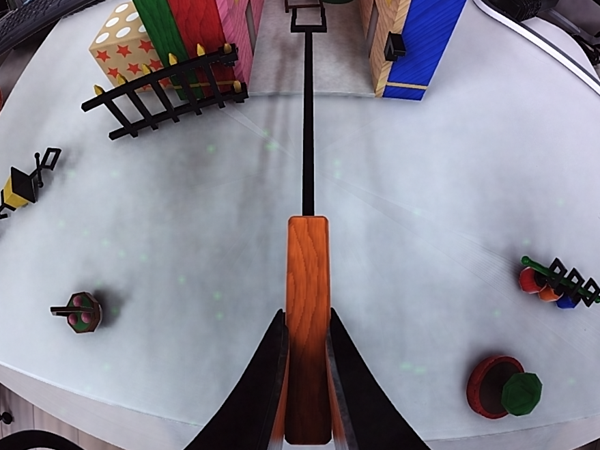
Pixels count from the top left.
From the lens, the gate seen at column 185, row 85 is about 16.3 cm away.
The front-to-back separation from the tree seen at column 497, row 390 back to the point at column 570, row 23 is 11.5 cm.
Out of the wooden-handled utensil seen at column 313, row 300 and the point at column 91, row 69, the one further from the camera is the point at column 91, row 69.
